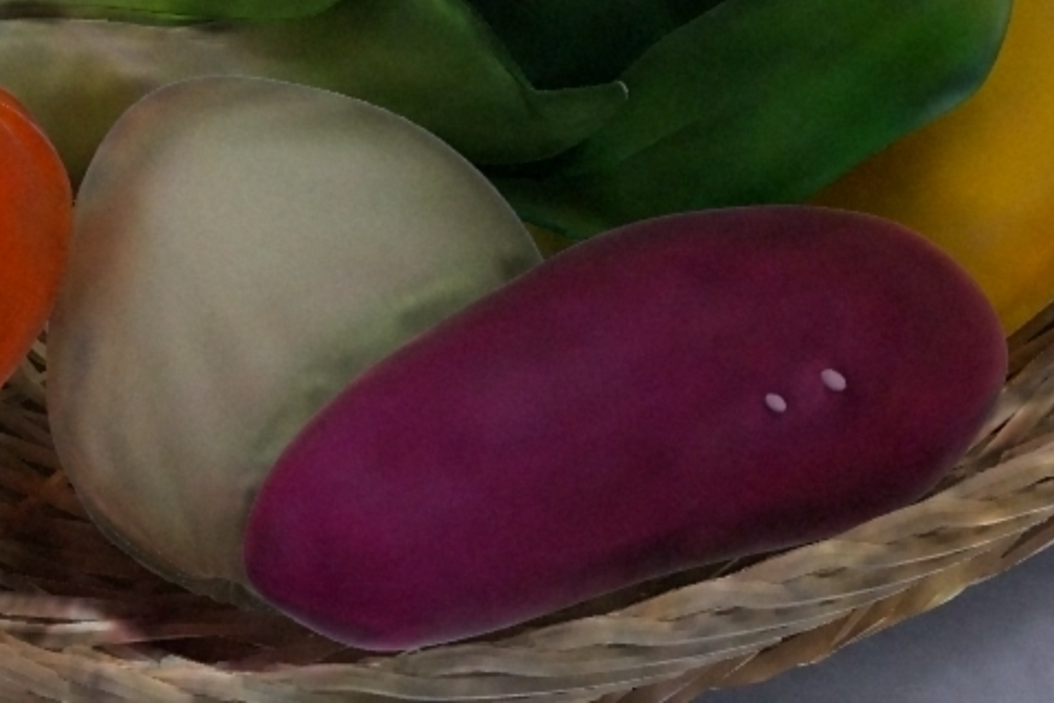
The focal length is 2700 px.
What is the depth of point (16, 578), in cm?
38.3
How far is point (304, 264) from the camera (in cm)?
34.7
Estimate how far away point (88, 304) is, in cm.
36.2
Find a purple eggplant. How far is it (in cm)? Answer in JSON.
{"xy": [585, 451], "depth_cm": 32.4}
